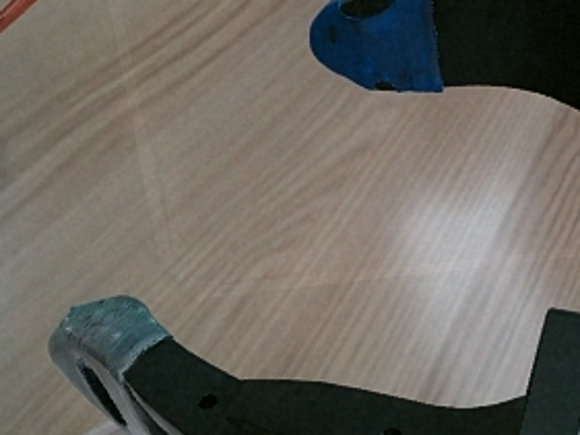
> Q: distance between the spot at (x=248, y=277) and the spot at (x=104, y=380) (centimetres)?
21.2 cm
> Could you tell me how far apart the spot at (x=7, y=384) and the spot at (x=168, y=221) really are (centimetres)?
8.4 cm
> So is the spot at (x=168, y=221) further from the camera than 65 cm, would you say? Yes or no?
no
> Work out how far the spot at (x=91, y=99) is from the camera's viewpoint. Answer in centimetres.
35.2 cm
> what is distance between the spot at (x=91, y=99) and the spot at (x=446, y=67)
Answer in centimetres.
21.0 cm
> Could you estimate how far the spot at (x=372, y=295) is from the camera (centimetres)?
32.9 cm
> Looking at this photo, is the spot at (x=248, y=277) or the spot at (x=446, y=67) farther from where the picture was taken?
the spot at (x=248, y=277)
